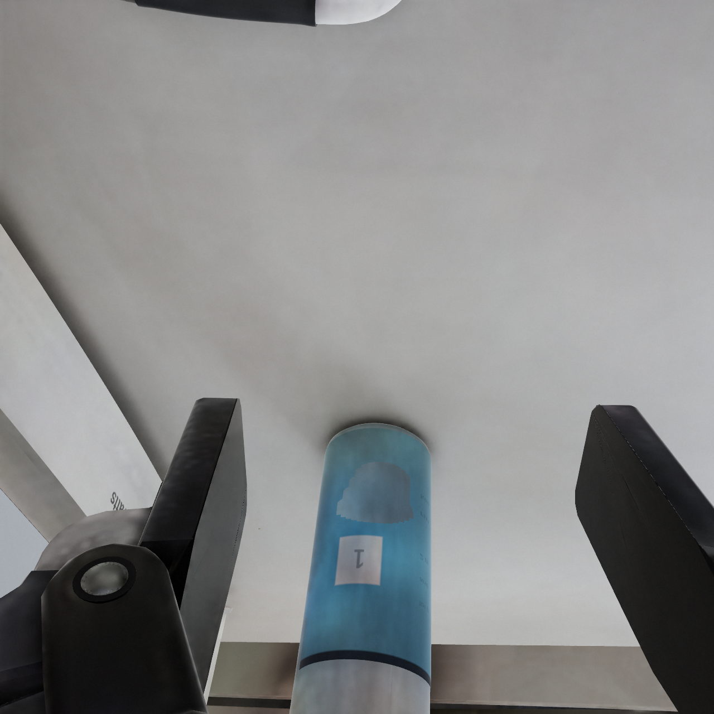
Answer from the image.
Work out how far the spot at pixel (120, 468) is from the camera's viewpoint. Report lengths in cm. Approx. 37.8 cm.
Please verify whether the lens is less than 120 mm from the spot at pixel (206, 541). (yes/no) Yes.
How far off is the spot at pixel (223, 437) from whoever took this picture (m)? Approx. 0.096 m.
